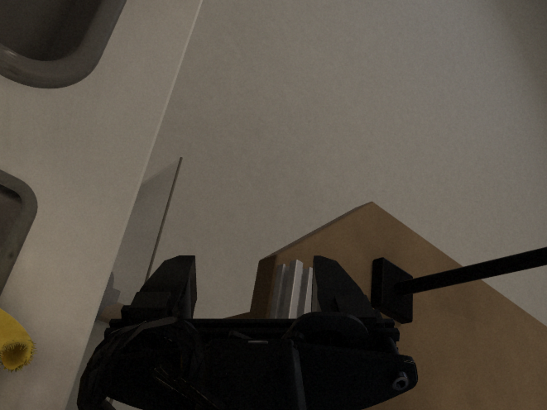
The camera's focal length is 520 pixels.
<question>Is distance camera to the spot at (314, 276) smaller than 50 centimetres?
A: No
B: Yes</question>
<answer>B</answer>
<question>Would you say the spot at (500, 370) is behind the spot at (338, 368), depth-wise, from the camera's view?
A: Yes
B: No</question>
<answer>A</answer>
<question>Say the depth of the spot at (52, 22).
A: 16 centimetres
B: 77 centimetres
C: 166 centimetres
D: 36 centimetres</question>
<answer>D</answer>
<question>Can you measure the spot at (101, 402) to the spot at (338, 368)?
A: 2 centimetres
B: 8 centimetres
C: 4 centimetres
D: 1 centimetre</question>
<answer>B</answer>
